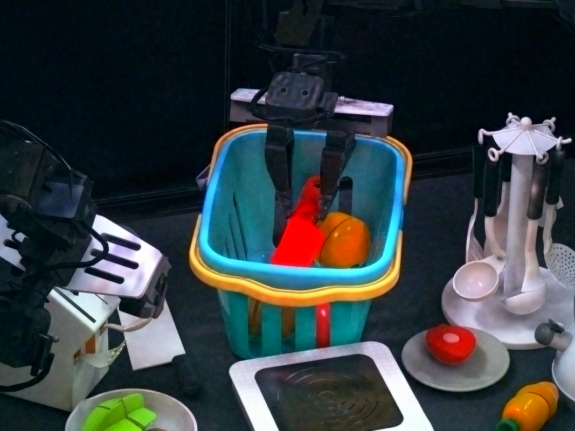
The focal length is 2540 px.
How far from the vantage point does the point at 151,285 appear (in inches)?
78.05

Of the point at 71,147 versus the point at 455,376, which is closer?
the point at 455,376

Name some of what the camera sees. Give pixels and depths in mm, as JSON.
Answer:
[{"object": "teal basket", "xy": [375, 198], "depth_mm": 2477}, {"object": "toy serving spoon", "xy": [516, 303], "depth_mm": 2390}, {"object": "red strawberry", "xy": [450, 346], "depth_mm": 2356}, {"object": "toy ladle", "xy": [472, 283], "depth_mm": 2413}]

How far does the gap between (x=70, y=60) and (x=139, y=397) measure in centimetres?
39.0

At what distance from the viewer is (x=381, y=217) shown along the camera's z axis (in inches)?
96.86

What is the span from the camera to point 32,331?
6.389 feet

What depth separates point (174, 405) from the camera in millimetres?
2275

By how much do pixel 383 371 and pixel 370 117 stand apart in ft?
1.284

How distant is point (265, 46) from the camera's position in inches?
91.50

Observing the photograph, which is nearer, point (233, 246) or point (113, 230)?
point (113, 230)

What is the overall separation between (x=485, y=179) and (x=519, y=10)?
320 millimetres

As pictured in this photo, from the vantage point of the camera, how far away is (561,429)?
90.61 inches

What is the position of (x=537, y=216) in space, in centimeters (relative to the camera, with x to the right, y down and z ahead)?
(23.1, 0.1, 235.4)

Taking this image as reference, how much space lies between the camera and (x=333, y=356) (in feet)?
7.636

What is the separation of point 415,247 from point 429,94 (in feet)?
0.583

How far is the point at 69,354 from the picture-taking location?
7.412 ft

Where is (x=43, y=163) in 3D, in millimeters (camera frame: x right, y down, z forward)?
(-183, -39, 1910)
